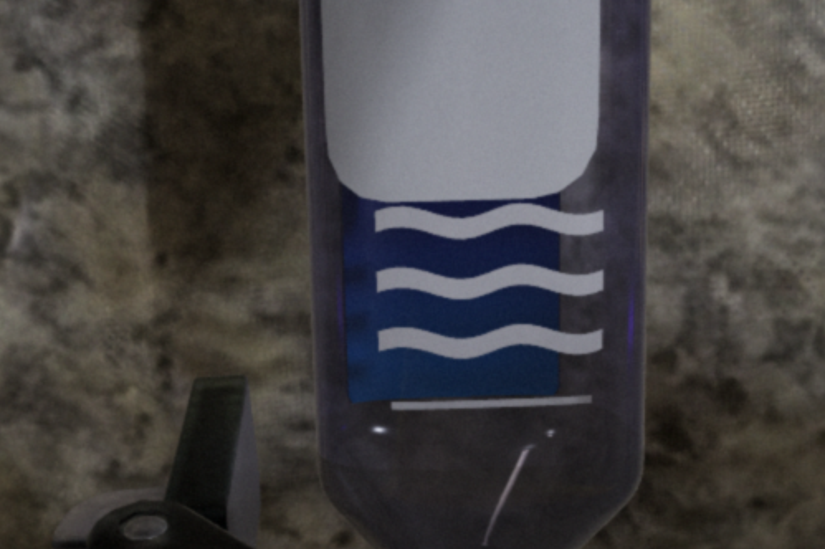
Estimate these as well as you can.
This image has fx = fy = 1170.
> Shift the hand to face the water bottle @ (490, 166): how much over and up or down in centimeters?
0.6 cm left / 2.5 cm up.
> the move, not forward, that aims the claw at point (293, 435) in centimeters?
4.2 cm left / 4.7 cm down.
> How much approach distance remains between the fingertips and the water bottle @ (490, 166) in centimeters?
3.1 cm.
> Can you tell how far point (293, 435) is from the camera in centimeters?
26.2 cm.
